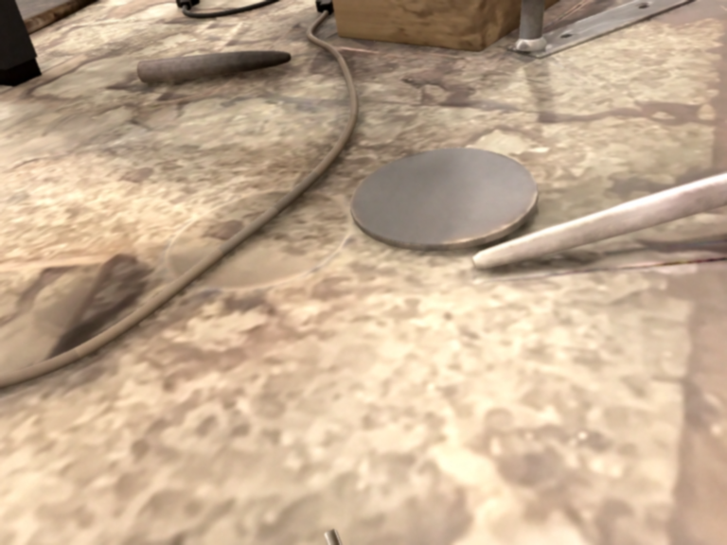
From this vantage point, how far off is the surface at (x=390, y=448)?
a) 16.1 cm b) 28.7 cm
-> b
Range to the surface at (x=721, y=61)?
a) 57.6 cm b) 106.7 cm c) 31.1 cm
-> a
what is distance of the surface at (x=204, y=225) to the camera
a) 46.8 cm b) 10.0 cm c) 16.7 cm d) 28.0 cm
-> a
